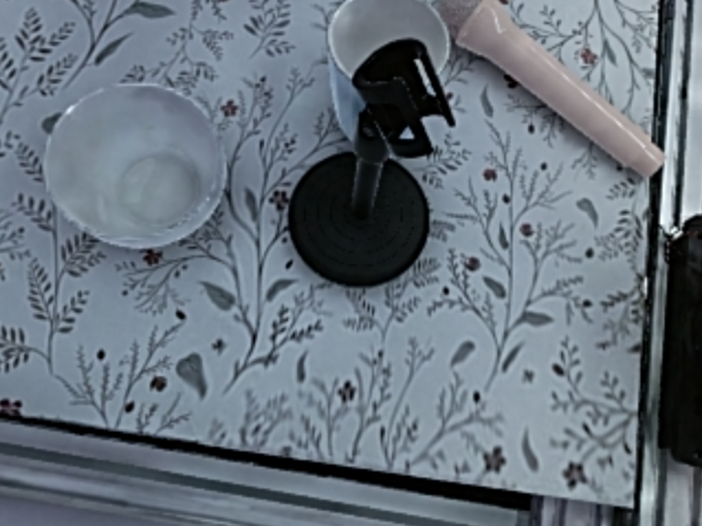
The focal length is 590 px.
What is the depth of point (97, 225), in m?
0.428
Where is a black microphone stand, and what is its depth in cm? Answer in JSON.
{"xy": [364, 227], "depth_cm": 46.1}
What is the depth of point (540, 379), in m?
0.472
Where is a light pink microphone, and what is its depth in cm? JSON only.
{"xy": [480, 29], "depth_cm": 49.9}
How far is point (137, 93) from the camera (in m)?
0.430
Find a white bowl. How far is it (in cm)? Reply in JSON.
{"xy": [130, 194], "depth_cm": 46.2}
